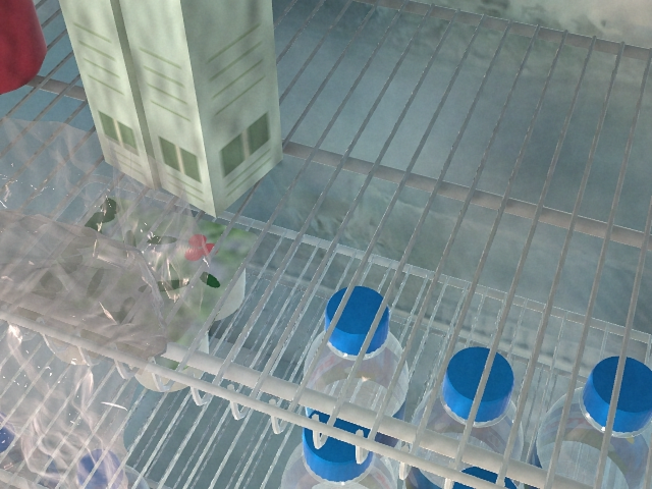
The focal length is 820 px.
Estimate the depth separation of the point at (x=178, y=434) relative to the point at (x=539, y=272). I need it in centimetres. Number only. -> 23.3
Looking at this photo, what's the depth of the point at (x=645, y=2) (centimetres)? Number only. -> 55.6
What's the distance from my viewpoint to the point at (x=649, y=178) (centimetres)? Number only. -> 65.6
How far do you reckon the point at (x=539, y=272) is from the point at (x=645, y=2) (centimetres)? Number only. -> 29.5
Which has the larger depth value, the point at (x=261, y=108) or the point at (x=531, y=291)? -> point at (x=531, y=291)
